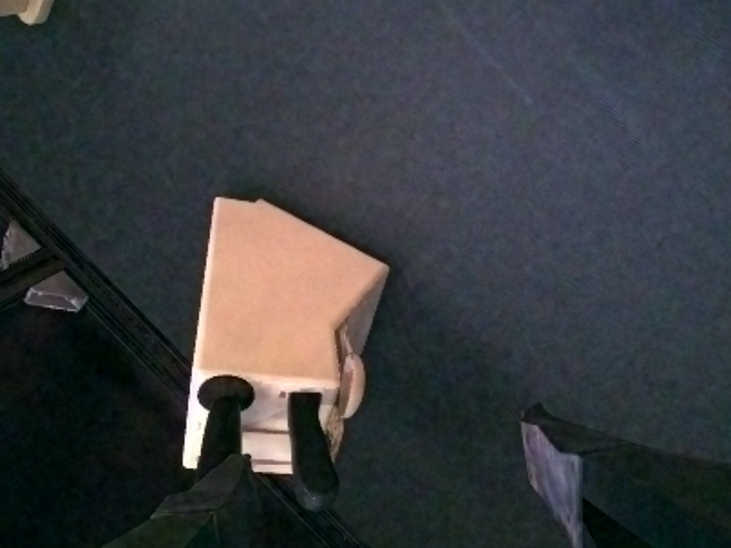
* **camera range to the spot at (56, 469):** 42.8 centimetres
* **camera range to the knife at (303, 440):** 26.2 centimetres
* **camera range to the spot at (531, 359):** 35.4 centimetres
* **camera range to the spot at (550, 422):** 14.1 centimetres
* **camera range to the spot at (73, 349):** 47.7 centimetres
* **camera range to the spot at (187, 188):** 41.5 centimetres
